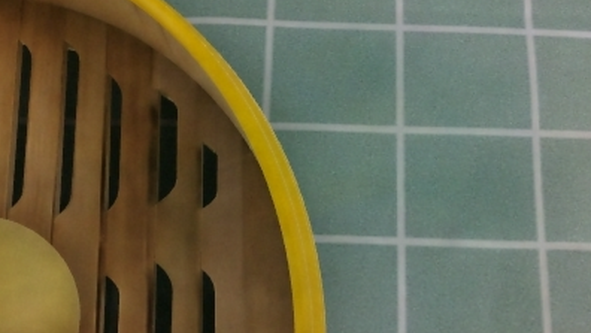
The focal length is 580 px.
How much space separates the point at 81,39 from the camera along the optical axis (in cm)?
18.2

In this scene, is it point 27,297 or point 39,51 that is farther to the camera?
point 39,51

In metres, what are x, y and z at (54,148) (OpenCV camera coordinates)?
(-0.073, -0.005, 0.174)

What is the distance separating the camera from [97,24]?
18.3 cm

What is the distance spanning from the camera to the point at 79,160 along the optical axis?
17.3cm

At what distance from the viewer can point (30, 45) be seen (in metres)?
0.18

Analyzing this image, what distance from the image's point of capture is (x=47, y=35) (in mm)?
182

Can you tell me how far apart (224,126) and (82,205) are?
48 mm

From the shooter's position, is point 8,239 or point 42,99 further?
point 42,99

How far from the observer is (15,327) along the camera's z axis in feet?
0.43

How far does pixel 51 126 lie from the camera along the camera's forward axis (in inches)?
6.91

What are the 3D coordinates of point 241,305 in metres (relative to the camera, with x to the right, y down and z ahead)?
(-0.016, 0.039, 0.163)

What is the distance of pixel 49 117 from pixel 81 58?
21mm

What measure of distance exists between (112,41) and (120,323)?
0.09m

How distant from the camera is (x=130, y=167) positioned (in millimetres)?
172

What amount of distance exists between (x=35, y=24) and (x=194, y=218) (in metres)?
0.08

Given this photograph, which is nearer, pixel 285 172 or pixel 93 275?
pixel 285 172

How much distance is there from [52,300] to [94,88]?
0.226 ft

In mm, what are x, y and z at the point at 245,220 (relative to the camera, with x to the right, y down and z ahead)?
(-15, 16, 169)

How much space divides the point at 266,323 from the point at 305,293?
0.04m

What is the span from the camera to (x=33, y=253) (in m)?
0.14
